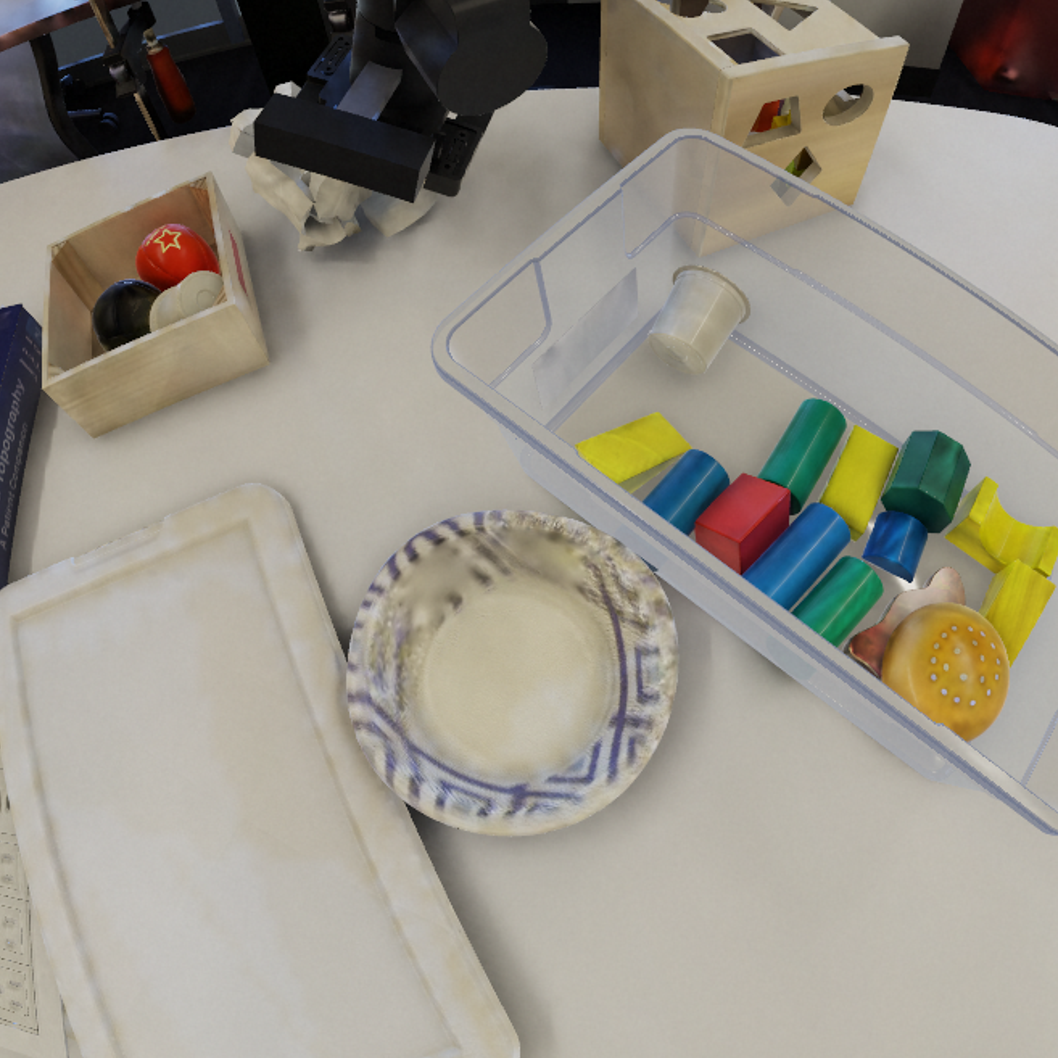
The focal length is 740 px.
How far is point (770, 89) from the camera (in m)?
0.354
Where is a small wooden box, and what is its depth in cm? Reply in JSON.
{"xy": [105, 392], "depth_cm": 39.6}
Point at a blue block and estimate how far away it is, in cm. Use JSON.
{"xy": [889, 537], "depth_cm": 35.2}
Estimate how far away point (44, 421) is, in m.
0.434
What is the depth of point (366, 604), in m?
0.331
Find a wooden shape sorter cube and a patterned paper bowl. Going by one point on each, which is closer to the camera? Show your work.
Wooden shape sorter cube: at (659, 58), depth ~ 39.0 cm
Patterned paper bowl: at (474, 712), depth ~ 33.9 cm
Depths: 33.9 < 39.0
Answer: patterned paper bowl
